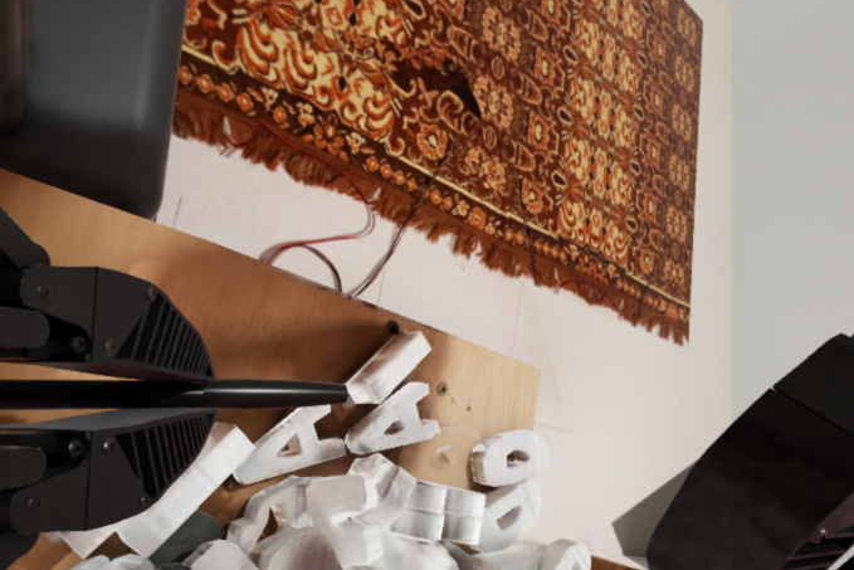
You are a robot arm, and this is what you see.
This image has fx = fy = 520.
From the look of it, the white block letter at pixel x=263, y=461 is 0.252 m from the camera.
The left-right offset of the white block letter at pixel x=263, y=461 with respect to the end effector is 0.001 m right.
